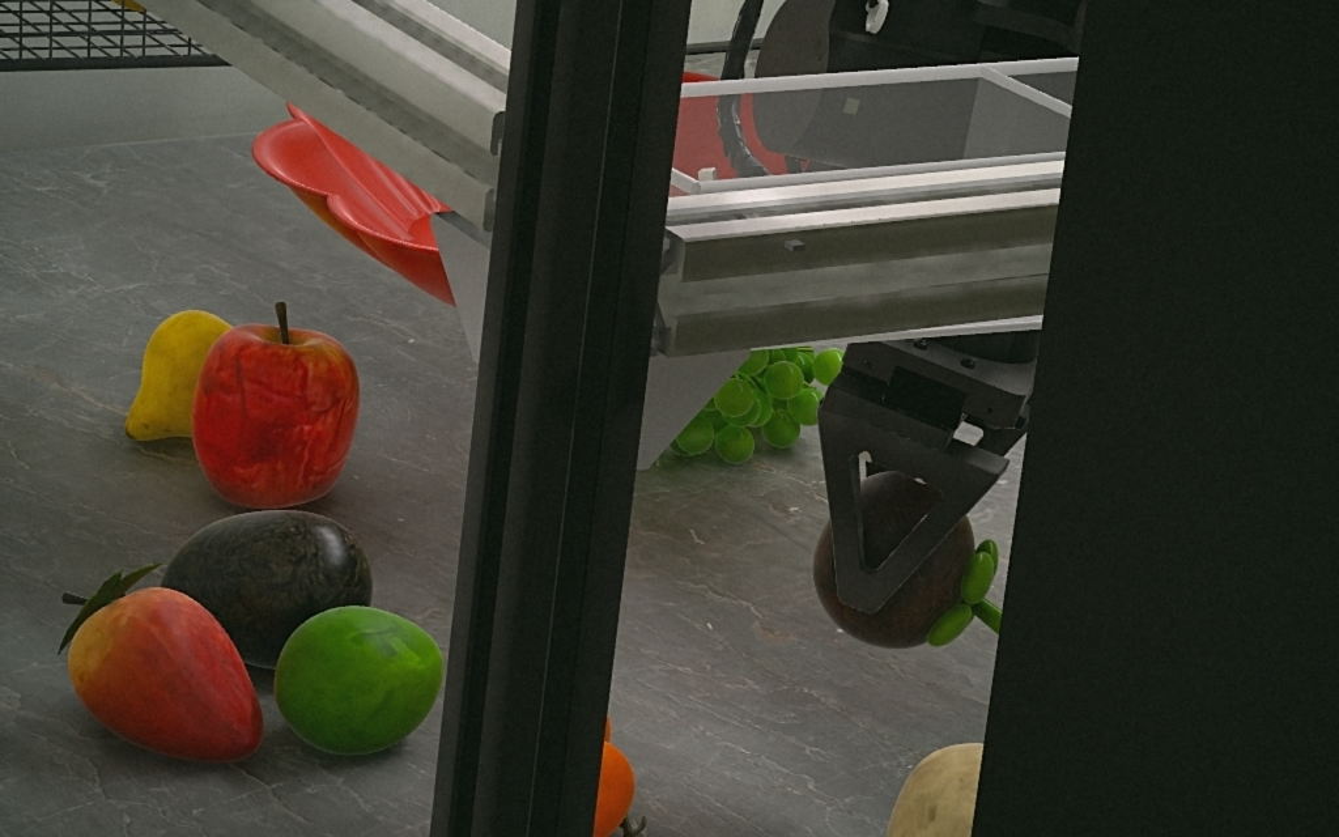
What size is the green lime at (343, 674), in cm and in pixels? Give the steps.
Physical size ≈ 5.9 cm
Edges: (285, 645), (426, 716)
Size in the image = √((426 − 285)² + (716 − 645)²) = 158 px
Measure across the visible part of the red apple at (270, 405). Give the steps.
Physical size ≈ 6.9 cm
Edges: (192, 405), (359, 405)
Size in the image = 359 − 192 = 167 px
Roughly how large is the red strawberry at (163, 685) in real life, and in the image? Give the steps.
Physical size ≈ 7.8 cm
Edges: (112, 576), (198, 761)
Size in the image = √((198 − 112)² + (761 − 576)²) = 204 px
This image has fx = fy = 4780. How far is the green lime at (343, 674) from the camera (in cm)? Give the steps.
Depth = focal length × physical size / size in the image = 4780 × 5.9 / 158 = 178.5 cm
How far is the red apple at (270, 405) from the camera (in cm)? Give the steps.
Depth = focal length × physical size / size in the image = 4780 × 6.9 / 167 = 197.5 cm
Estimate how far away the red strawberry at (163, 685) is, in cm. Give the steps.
Depth = focal length × physical size / size in the image = 4780 × 7.8 / 204 = 182.8 cm
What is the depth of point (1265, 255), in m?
0.881
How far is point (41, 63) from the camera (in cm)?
151.9
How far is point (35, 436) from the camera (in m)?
2.027
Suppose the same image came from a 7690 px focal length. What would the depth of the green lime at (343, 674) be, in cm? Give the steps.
Depth = focal length × physical size / size in the image = 7690 × 5.9 / 158 = 287.2 cm
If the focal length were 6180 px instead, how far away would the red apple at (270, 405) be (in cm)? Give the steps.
Depth = focal length × physical size / size in the image = 6180 × 6.9 / 167 = 255.3 cm
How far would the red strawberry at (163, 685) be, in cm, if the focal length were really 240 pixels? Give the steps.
Depth = focal length × physical size / size in the image = 240 × 7.8 / 204 = 9.2 cm
